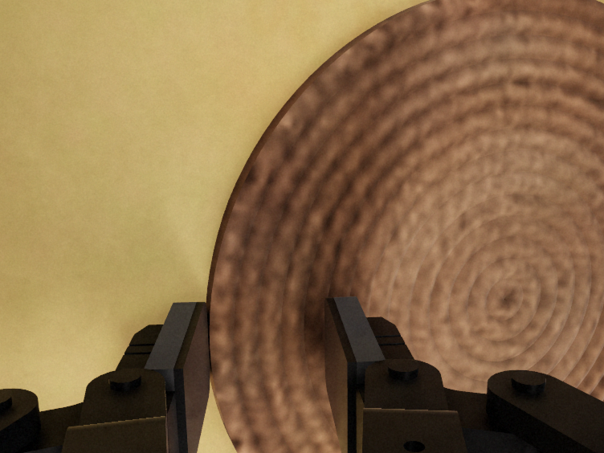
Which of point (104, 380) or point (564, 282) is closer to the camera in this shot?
point (104, 380)

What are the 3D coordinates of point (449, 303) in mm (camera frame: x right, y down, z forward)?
(37, 19, 176)

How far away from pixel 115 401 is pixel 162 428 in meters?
0.021

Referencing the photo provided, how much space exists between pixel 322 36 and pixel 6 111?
67 mm

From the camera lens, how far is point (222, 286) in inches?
5.98

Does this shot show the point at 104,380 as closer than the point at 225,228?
Yes

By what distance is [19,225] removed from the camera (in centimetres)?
13.9

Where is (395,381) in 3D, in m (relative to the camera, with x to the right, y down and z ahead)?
(0.015, 0.024, 0.109)

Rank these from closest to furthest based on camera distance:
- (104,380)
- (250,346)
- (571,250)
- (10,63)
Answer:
(104,380) → (10,63) → (250,346) → (571,250)

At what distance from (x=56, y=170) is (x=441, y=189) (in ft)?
0.283

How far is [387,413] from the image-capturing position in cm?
8.9

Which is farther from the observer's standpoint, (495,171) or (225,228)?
(495,171)

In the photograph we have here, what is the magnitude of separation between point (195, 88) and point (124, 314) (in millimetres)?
50

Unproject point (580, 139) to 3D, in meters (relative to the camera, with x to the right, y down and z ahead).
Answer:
(0.071, -0.022, 0.179)

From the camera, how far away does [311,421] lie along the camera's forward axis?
16.8cm

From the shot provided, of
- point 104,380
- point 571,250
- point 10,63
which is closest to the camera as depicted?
point 104,380

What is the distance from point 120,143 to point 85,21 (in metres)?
0.024

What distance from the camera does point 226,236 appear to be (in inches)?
5.92

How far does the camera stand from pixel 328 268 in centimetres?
16.0

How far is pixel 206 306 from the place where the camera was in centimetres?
15.6

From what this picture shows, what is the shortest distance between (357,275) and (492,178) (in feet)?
0.136

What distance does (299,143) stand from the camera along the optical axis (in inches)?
5.97

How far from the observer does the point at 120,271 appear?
0.148 meters
